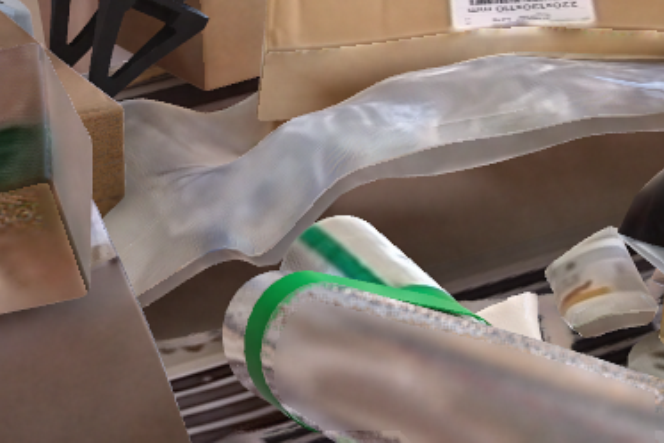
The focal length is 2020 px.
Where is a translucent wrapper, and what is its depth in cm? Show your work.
Pixel: (597, 306)
Edge pixels: (559, 311), (636, 270)
Span in the image = √((636 − 559)² + (311 − 270)²) = 87 px
True span ≈ 4.7 cm
Depth = focal length × true span / span in the image = 2020 × 4.7 / 87 = 109.1 cm
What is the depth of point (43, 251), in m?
0.872
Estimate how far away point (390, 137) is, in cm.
104.2
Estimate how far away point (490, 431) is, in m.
0.582
